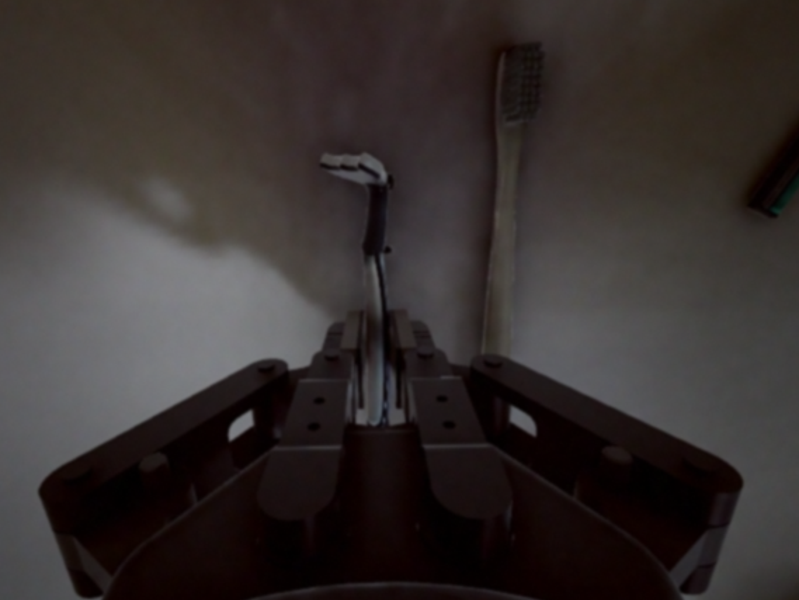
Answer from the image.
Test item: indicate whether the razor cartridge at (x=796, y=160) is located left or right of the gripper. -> right
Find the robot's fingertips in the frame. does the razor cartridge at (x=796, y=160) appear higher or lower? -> higher
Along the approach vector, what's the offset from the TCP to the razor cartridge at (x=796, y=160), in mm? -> 15
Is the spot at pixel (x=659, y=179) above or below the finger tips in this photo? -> above
